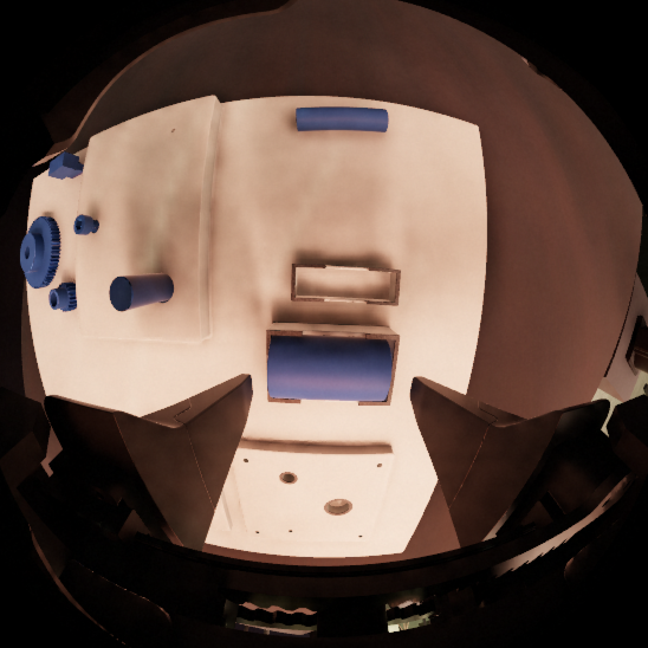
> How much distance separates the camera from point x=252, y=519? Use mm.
166 millimetres
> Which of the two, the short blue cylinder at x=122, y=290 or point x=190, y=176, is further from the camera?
point x=190, y=176
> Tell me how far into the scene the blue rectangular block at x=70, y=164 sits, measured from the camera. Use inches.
3.9 inches
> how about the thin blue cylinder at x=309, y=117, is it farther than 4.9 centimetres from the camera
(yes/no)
yes
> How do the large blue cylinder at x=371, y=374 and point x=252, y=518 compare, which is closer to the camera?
the large blue cylinder at x=371, y=374
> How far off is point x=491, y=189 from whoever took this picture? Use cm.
13.6 centimetres
